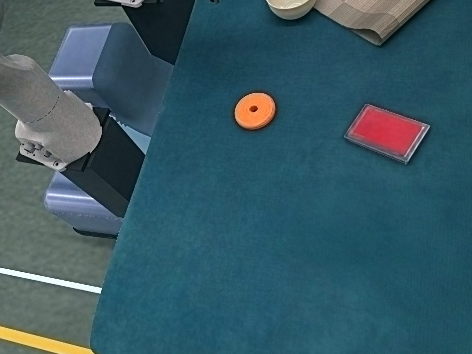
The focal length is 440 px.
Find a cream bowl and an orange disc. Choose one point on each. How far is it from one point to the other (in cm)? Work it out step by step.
Cream bowl: pixel (286, 0), depth ≈ 102.5 cm
Orange disc: pixel (244, 113), depth ≈ 93.3 cm
Difference in the image plane ≈ 30.6 cm
Depth difference = 102.5 − 93.3 = 9.2 cm
Distance = √(difference in the image plane² + depth difference²) = √(30.6² + 9.2²) = 32.0 cm
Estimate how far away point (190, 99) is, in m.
1.01
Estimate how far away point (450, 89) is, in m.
0.84
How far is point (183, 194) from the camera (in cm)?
91.9
